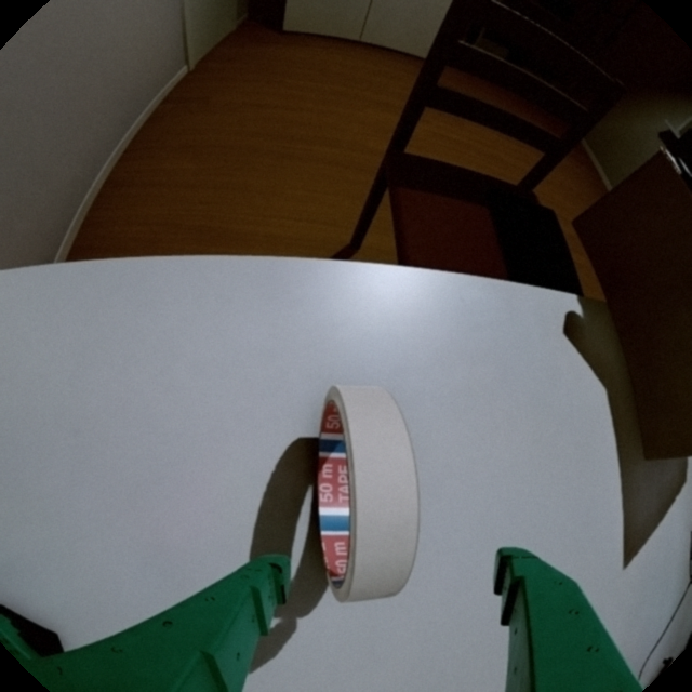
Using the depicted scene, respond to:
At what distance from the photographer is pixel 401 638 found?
0.456 feet

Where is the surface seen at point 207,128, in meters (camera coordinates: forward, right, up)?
(1.092, -0.634, 0.994)

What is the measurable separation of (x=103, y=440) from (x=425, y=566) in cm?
20.9

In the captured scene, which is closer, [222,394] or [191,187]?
[222,394]

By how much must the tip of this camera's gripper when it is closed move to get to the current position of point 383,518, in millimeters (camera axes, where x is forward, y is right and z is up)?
(15, 10, 5)

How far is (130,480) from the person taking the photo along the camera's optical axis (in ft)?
0.452

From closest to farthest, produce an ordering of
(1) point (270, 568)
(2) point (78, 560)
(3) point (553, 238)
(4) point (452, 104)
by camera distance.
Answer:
1. (1) point (270, 568)
2. (2) point (78, 560)
3. (4) point (452, 104)
4. (3) point (553, 238)

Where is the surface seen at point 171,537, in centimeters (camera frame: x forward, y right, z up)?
(13.4, -9.8, -10.8)

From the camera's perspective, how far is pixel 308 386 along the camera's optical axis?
17.5cm

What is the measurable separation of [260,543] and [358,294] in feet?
0.527

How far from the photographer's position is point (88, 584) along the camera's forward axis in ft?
0.354

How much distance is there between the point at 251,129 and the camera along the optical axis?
1130 millimetres

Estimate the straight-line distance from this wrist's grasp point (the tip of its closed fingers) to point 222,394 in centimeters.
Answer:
12.5

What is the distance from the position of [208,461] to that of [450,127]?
196.4cm

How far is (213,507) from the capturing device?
0.477 ft

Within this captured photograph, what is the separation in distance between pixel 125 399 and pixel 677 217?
1.515 ft

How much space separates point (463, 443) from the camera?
18.4 cm

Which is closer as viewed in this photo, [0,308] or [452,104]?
[0,308]

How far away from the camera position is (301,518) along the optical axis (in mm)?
154

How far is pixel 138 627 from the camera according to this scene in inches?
0.98

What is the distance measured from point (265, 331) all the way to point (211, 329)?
33 mm

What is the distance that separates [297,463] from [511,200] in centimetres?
72.7

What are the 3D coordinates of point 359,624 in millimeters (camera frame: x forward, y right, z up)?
(139, 8, -171)

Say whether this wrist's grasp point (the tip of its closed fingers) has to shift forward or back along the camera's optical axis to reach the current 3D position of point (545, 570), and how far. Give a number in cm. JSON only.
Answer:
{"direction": "back", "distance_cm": 2.1}

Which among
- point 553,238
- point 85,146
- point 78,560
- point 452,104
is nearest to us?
point 78,560

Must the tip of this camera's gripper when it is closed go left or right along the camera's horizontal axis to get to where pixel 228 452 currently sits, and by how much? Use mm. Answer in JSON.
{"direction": "left", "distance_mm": 64}

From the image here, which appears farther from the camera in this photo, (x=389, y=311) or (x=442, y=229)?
(x=442, y=229)
